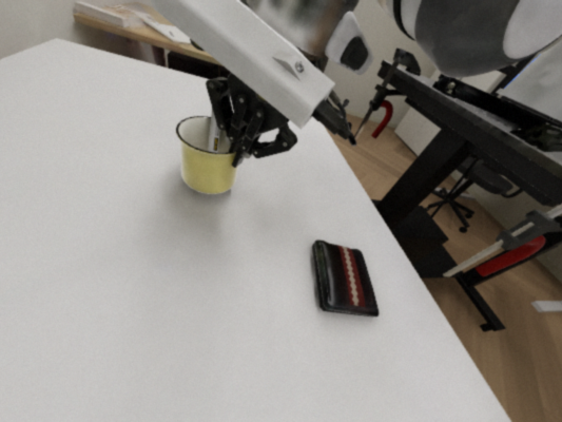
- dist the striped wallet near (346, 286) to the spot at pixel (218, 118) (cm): 28.1
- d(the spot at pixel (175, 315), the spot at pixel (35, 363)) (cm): 10.3
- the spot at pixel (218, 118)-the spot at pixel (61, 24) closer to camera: spot at pixel (218, 118)
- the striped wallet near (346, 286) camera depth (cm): 28.2
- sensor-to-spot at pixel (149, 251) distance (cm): 27.3
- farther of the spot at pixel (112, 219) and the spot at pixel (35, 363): spot at pixel (112, 219)
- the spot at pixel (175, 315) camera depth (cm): 23.2
